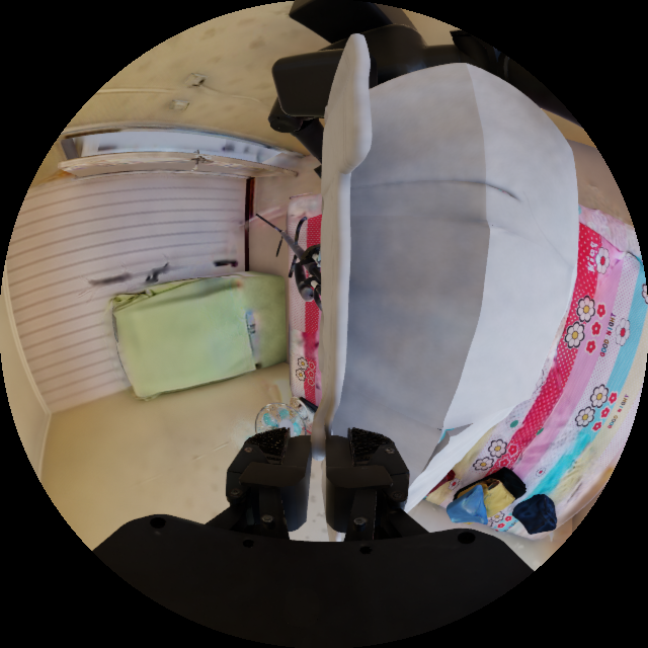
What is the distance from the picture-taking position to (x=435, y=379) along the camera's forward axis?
0.151 m

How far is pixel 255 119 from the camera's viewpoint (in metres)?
0.949

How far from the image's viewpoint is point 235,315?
193.3 centimetres

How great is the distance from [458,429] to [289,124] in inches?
24.88

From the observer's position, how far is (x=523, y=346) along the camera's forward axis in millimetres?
141

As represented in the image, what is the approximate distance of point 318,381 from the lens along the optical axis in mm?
1306

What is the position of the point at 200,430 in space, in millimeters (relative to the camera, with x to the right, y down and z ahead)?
(-937, 813, 1393)

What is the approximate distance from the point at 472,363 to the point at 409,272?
0.268 ft

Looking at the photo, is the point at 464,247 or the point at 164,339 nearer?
the point at 464,247

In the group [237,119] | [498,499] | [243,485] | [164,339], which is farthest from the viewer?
[164,339]

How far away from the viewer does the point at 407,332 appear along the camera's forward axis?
16.2 cm

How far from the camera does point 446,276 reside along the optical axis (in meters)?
0.134

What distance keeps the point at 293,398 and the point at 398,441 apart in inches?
54.10

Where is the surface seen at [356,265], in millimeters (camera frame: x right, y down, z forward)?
(27, -48, 179)

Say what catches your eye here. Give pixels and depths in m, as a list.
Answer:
- black metal coat rack [308, 296]: 0.635 m
- folded blue garment [459, 512]: 0.603 m
- folded mustard garment [494, 496]: 0.524 m
- white cloth [421, 327]: 0.152 m

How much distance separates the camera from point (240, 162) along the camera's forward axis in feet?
4.308

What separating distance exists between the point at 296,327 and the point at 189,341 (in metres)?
1.061

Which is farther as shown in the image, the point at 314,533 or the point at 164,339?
the point at 164,339
